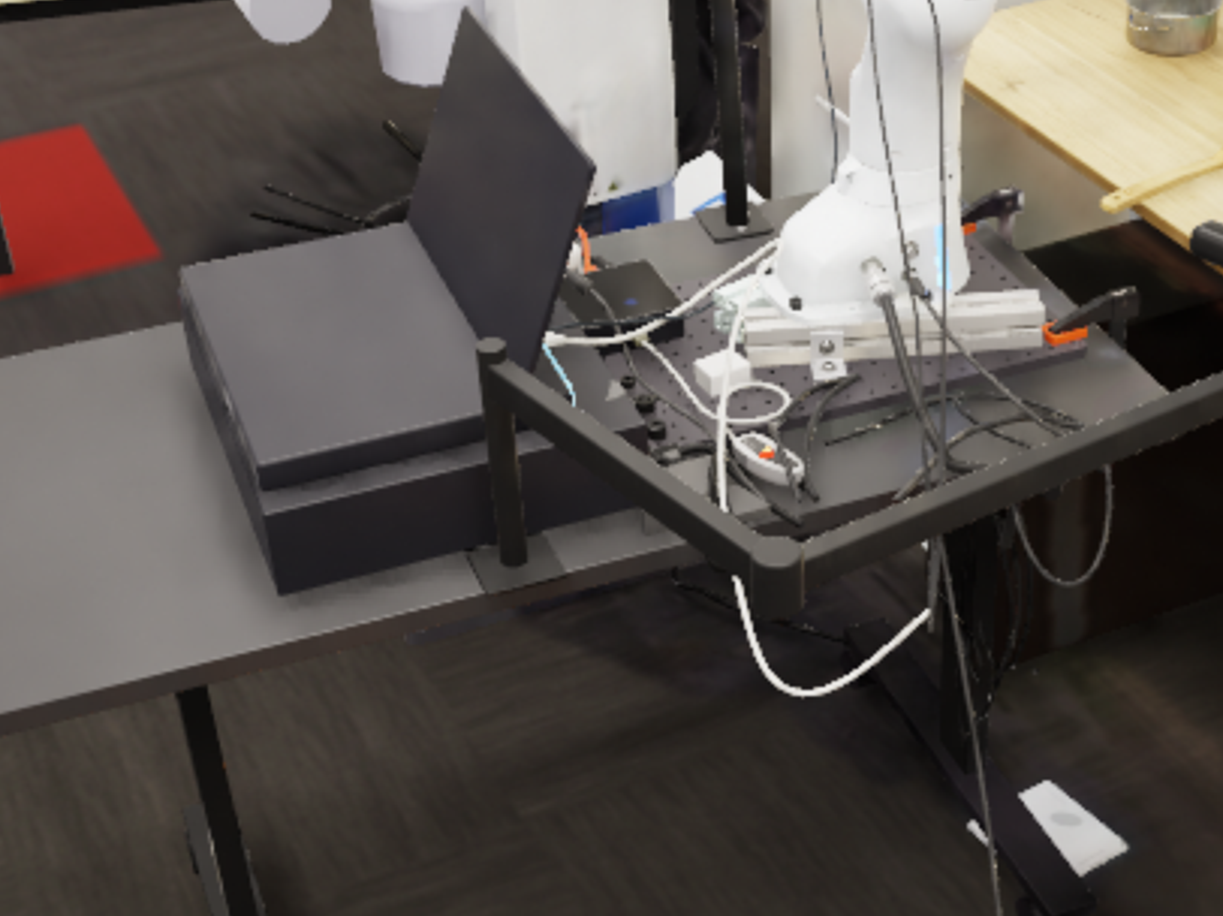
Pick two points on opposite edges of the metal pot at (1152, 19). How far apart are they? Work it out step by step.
Actual span ≈ 11.3 cm
Opposite edges: (1126, 18), (1219, 18)
Span in pixels = 1219 - 1126 = 93 px
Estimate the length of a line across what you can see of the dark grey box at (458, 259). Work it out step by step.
Actual span ≈ 40.0 cm
Opposite edges: (247, 455), (581, 146)
Span in pixels = √((581 - 247)² + (455 - 146)²) = 455 px
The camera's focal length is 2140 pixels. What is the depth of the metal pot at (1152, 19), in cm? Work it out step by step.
Distance from the camera = focal length × actual span / span in pixels = 2140 × 11.3 / 93 = 260.0 cm
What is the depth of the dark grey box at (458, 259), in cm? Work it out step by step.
Distance from the camera = focal length × actual span / span in pixels = 2140 × 40.0 / 455 = 188.1 cm
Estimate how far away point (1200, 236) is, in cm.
176.1
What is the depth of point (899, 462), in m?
2.062
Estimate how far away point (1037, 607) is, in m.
2.888
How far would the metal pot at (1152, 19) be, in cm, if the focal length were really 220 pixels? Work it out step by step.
Distance from the camera = focal length × actual span / span in pixels = 220 × 11.3 / 93 = 26.7 cm
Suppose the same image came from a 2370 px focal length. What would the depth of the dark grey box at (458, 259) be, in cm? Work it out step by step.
Distance from the camera = focal length × actual span / span in pixels = 2370 × 40.0 / 455 = 208.4 cm
